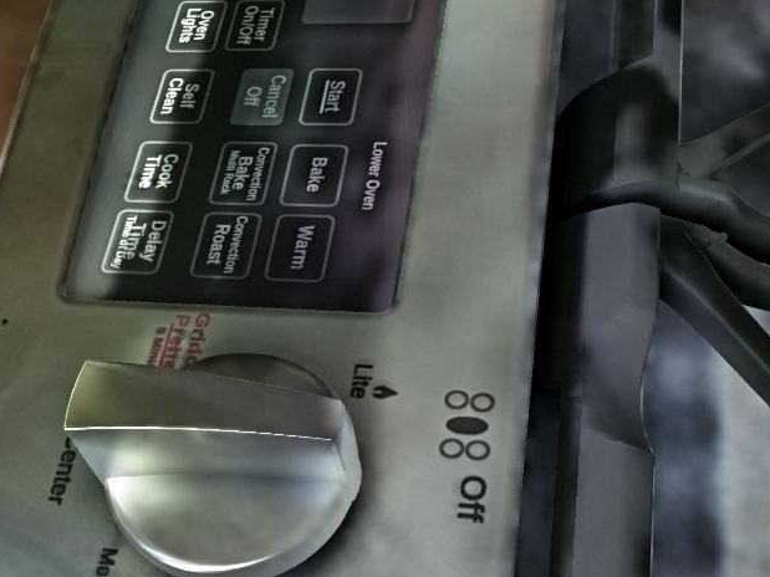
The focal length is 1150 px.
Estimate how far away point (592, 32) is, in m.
0.335
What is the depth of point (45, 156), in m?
0.304
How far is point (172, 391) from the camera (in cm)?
22.0
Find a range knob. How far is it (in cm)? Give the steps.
Pixel: (197, 506)
Opposite edges: (97, 475), (360, 463)
Apparent span = sqrt((360 - 97)**2 + (475 - 463)**2) = 263 px
Real span ~ 5.5 cm
Depth = focal length * real span / apparent span = 1150 * 5.5 / 263 = 24.0 cm
